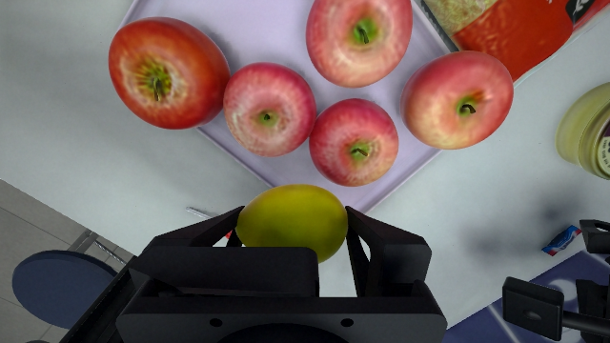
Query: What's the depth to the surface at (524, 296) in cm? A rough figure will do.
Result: 23
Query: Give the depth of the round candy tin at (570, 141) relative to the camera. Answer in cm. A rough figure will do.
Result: 26
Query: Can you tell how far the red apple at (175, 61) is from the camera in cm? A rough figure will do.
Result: 17
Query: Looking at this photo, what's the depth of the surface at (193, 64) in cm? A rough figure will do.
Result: 17
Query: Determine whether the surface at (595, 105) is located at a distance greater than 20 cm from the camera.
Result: Yes
